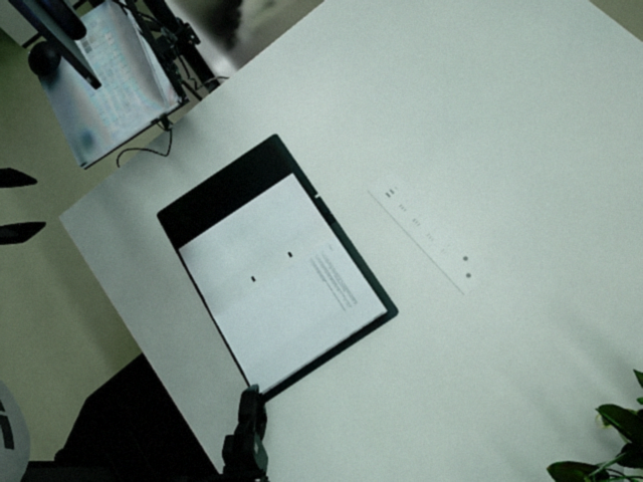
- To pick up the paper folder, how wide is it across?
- 0.32 metres
